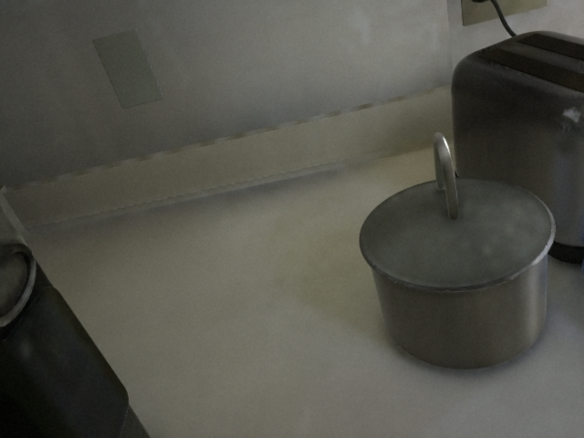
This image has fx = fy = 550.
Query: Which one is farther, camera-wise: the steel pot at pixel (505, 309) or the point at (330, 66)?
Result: the point at (330, 66)
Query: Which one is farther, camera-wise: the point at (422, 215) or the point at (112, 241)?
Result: the point at (112, 241)
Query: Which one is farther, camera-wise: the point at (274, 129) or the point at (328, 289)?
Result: the point at (274, 129)
